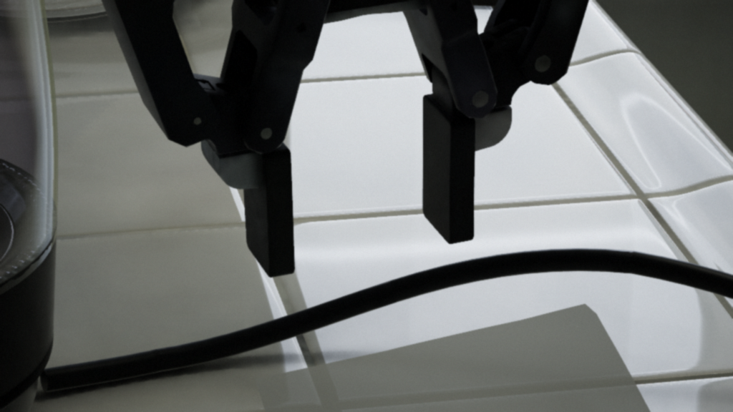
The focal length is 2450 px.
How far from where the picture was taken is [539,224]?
94.5 cm

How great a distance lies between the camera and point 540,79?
648 millimetres

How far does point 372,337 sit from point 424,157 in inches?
7.57

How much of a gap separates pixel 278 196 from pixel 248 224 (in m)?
0.025

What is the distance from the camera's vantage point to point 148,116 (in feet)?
3.441

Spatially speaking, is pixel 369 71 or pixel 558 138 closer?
pixel 558 138

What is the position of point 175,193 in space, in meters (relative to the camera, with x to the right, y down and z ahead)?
(-0.076, -0.005, 0.971)

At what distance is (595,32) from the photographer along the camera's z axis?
113.9cm

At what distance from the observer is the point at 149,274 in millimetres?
901

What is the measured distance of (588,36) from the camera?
113.7 cm

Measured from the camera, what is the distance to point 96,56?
1.118 metres

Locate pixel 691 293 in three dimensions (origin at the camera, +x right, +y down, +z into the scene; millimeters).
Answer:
(118, 32, 889)

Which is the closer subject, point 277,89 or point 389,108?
point 277,89

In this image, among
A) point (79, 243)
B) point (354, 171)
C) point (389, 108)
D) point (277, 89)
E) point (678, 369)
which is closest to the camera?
point (277, 89)

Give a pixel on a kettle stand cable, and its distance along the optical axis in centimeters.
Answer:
(625, 265), 82.0 centimeters

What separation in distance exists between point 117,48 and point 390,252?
0.257 meters

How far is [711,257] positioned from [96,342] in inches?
9.24

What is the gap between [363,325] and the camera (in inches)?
33.96
